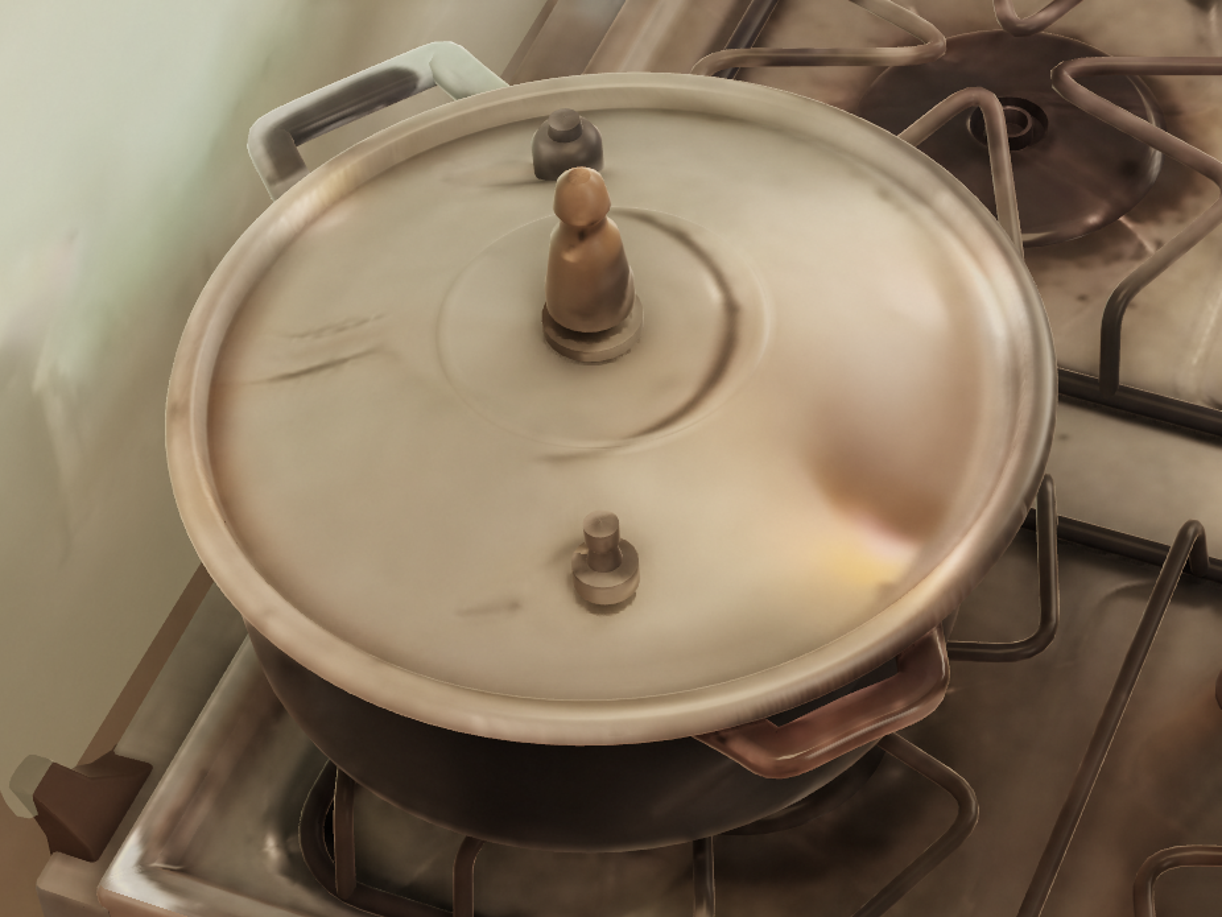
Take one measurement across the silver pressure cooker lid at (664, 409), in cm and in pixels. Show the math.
Real size ≈ 24.6 cm
Edge pixels: (166, 409), (1057, 409)
Size in the image = 1057 − 166 = 891 px
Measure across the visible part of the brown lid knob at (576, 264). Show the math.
Real size ≈ 2.2 cm
Edge pixels: (547, 264), (629, 264)
Size in the image = 629 − 547 = 82 px
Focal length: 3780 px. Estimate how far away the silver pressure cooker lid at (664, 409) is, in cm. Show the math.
Depth = focal length × real size / size in the image = 3780 × 24.6 / 891 = 104.4 cm
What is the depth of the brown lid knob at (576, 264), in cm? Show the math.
Depth = focal length × real size / size in the image = 3780 × 2.2 / 82 = 101.4 cm
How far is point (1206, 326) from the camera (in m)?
1.24
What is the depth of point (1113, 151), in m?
1.29
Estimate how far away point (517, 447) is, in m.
1.01
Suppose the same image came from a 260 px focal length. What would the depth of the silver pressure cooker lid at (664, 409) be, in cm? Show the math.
Depth = focal length × real size / size in the image = 260 × 24.6 / 891 = 7.2 cm
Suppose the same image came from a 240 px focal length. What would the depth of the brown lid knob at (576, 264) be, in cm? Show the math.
Depth = focal length × real size / size in the image = 240 × 2.2 / 82 = 6.4 cm
